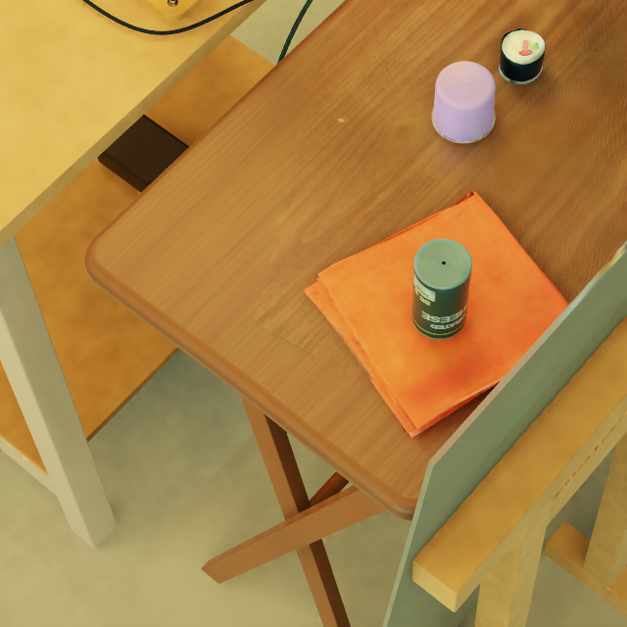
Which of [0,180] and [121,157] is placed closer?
[0,180]

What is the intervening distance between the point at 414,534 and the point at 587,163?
1.127ft

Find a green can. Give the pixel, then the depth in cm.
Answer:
(434, 301), 121.7 cm

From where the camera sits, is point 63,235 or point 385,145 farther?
point 63,235

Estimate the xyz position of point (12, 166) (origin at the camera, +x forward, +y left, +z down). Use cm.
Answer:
(137.3, 23.5, -11.5)

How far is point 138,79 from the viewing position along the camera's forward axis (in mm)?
1409

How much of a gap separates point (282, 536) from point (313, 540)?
69 mm

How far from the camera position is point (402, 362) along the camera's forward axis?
125.9 centimetres

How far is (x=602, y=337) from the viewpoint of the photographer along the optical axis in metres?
1.303

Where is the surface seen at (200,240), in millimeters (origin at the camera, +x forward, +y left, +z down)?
(1324, 85, -55)

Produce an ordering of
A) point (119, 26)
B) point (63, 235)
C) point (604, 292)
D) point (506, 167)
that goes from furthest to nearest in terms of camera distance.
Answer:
point (63, 235) → point (119, 26) → point (506, 167) → point (604, 292)

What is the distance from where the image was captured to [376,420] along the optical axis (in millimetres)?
1247

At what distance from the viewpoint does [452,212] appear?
1.316 m

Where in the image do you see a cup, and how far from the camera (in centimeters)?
(459, 86), 132.7 centimeters

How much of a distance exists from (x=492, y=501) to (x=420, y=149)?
0.919ft

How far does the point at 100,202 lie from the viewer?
201.1 cm

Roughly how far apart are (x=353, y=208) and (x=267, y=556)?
1.590 ft

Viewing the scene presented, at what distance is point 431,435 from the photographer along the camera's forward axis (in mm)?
1239

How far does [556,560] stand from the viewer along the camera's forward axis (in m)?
1.921
